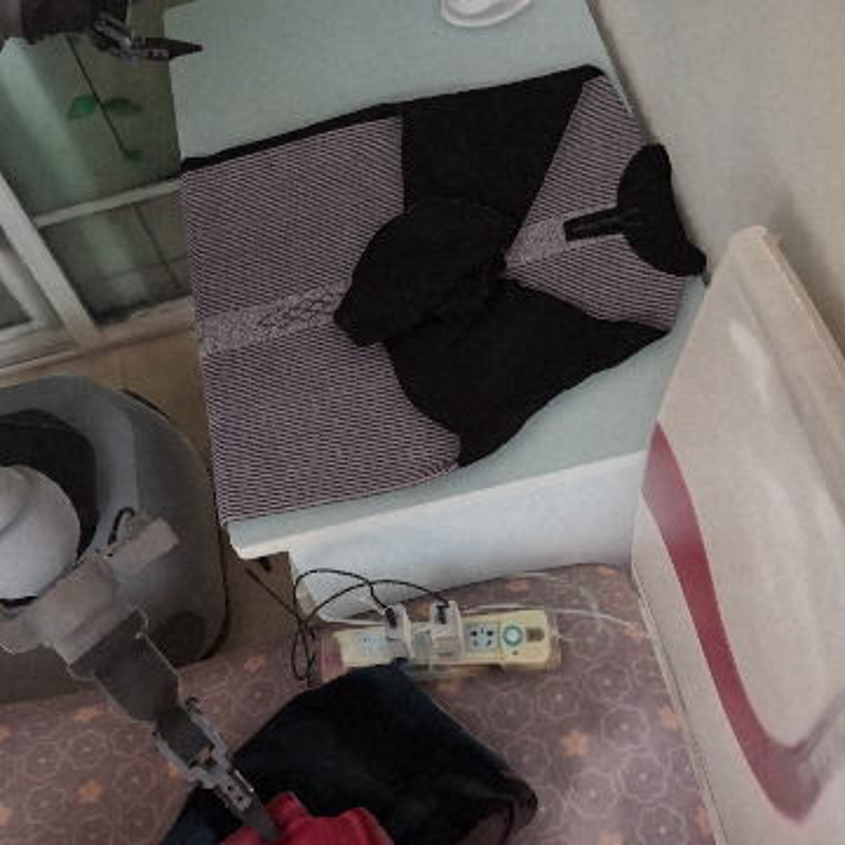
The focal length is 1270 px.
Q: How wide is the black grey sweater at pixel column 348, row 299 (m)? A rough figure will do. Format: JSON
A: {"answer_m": 0.5}
